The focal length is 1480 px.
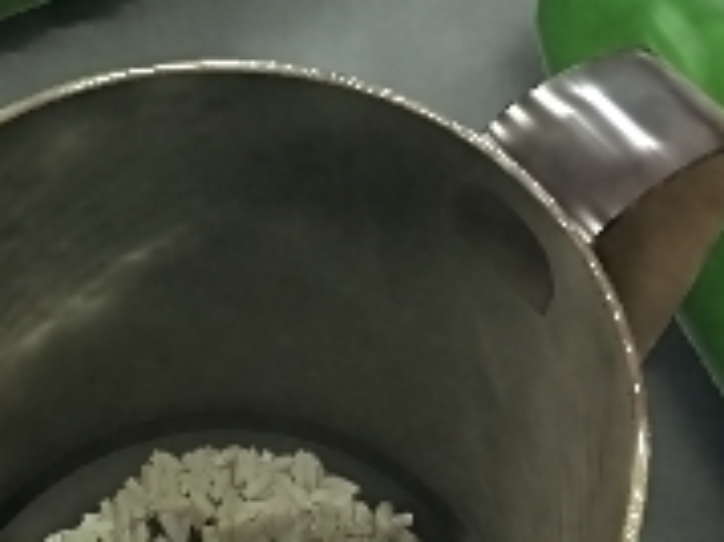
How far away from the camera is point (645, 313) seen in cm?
17.4

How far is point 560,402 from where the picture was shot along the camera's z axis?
141 millimetres

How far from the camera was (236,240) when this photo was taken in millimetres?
159

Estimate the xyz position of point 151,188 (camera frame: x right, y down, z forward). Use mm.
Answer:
(-21, -8, 149)

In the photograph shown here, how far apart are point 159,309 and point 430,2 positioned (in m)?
0.103

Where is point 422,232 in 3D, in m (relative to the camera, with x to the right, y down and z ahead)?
(0.006, -0.004, 0.149)

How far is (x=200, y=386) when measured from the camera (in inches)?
7.54

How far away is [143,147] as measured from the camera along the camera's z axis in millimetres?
144

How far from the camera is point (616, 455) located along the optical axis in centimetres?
12.4

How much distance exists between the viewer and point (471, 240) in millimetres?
141

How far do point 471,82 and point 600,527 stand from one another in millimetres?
129

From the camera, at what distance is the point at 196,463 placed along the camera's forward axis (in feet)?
0.637

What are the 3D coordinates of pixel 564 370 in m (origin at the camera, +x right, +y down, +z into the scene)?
(0.019, 0.009, 0.138)

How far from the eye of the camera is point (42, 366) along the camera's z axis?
16.8cm
